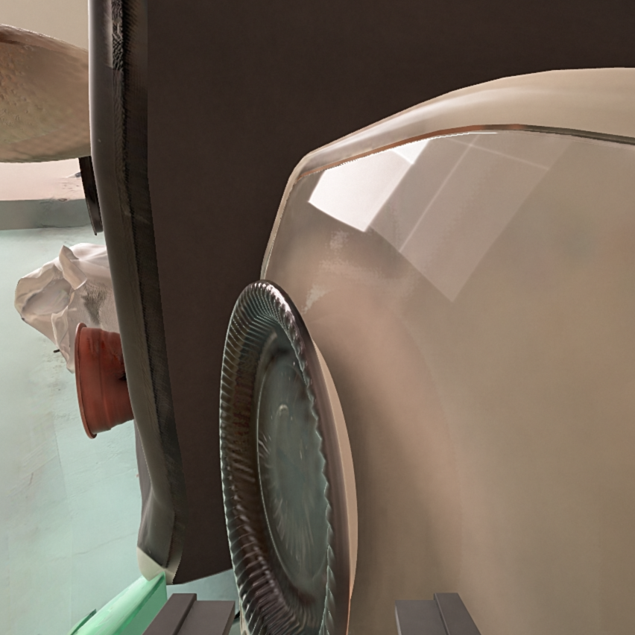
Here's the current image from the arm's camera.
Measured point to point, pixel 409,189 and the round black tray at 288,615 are 8 inches apart.
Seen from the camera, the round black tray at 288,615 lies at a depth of 8 inches.
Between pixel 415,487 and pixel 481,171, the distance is 4 inches.
